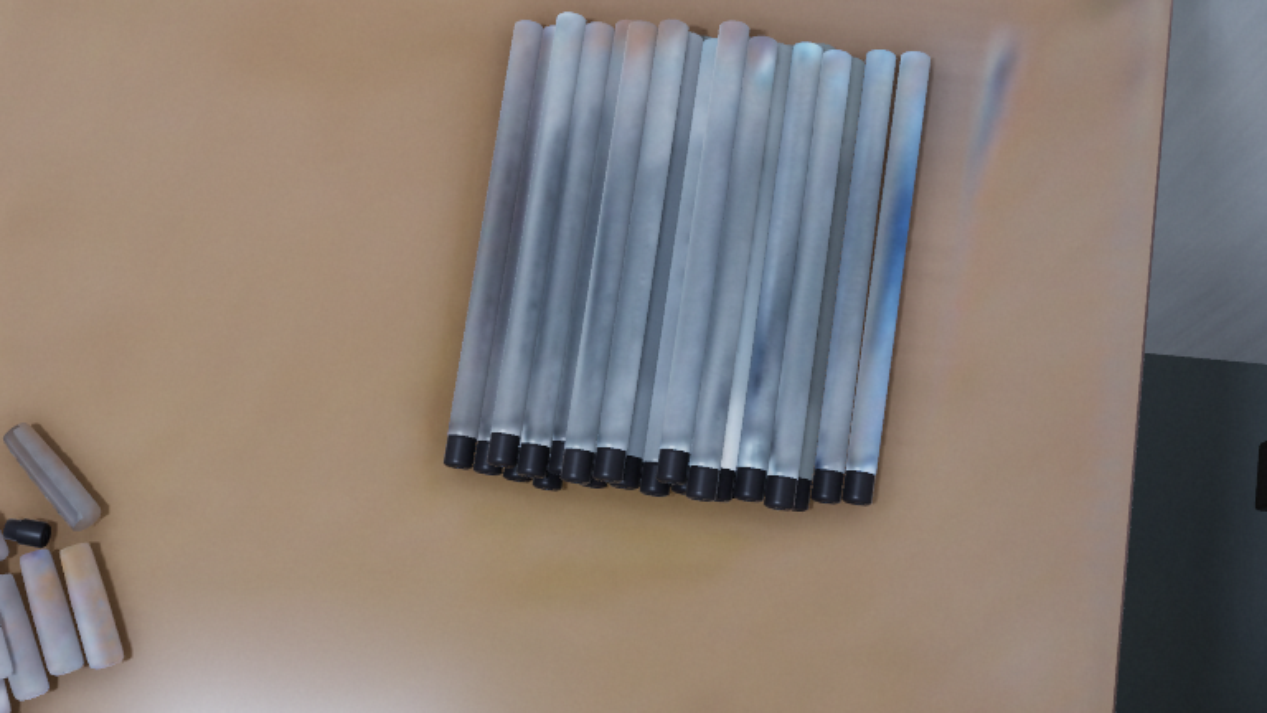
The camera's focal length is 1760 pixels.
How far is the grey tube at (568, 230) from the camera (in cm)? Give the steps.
True size ≈ 14.6 cm
Opposite edges: (530, 476), (601, 21)
Apparent size = √((601 − 530)² + (476 − 21)²) = 461 px
Distance = focal length × true size ÷ apparent size = 1760 × 14.6 ÷ 461 = 55.7 cm
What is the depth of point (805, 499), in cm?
54.0
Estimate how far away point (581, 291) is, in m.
0.55
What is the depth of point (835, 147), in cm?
55.1
